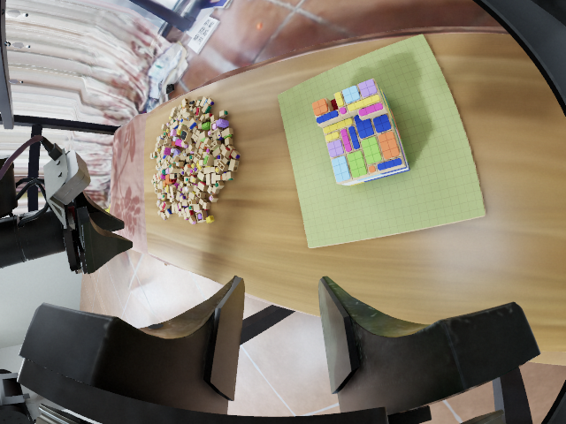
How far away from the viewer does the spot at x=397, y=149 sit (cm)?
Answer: ~19.8 centimetres
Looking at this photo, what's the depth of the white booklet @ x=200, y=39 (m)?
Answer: ~1.123 metres
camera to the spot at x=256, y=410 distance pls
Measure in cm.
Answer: ~102.5 centimetres
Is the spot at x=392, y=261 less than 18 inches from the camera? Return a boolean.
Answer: true
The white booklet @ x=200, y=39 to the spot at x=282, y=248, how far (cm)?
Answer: ~131.2 centimetres
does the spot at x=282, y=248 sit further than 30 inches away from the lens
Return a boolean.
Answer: false
